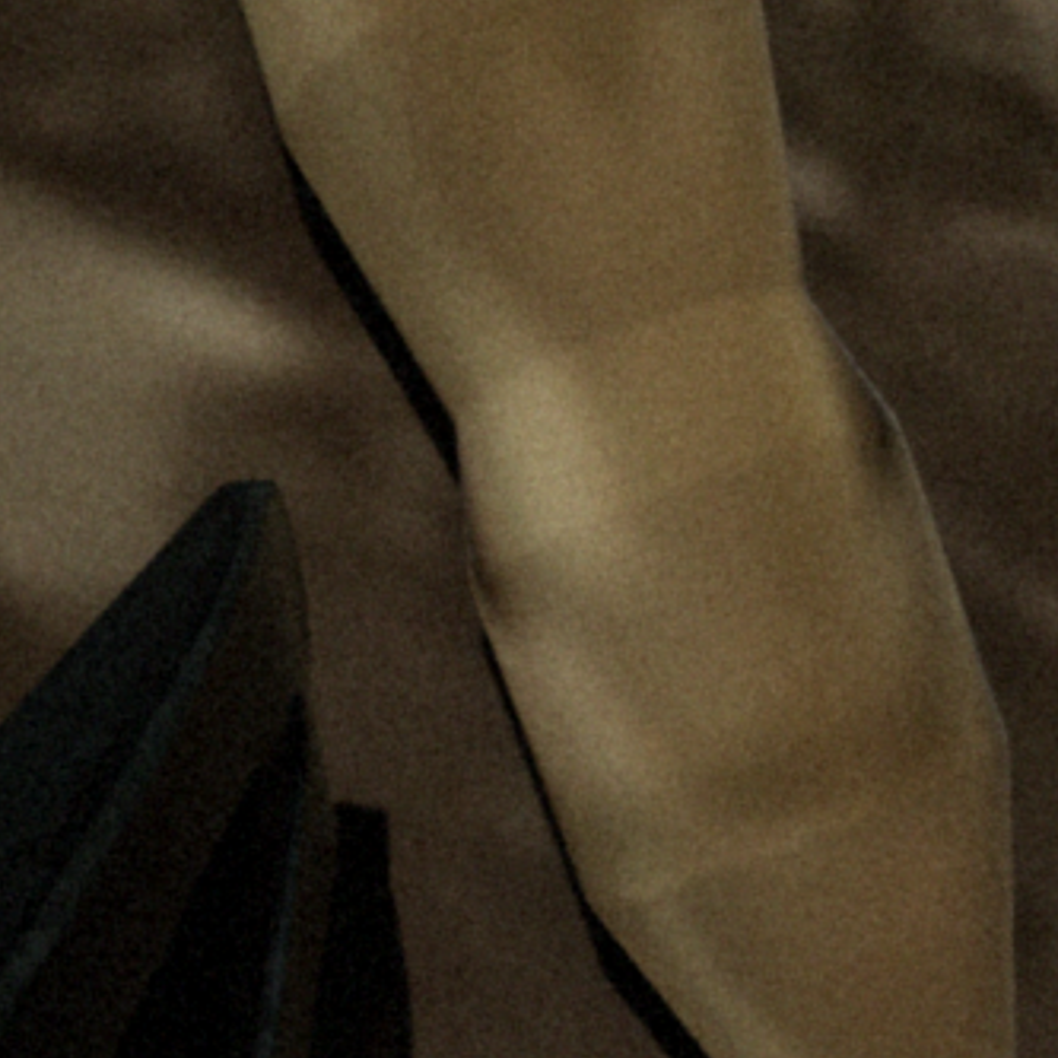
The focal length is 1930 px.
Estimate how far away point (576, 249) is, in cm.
12.9
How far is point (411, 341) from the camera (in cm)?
13.9
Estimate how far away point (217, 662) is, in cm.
9.0
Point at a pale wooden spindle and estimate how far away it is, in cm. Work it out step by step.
Pixel: (459, 39)
Edges: (464, 513), (866, 381)
Size in the image = √((866 - 464)² + (513 - 381)²) = 423 px
Real size ≈ 2.9 cm
Distance from the camera = focal length × real size / size in the image = 1930 × 2.9 / 423 = 13.2 cm
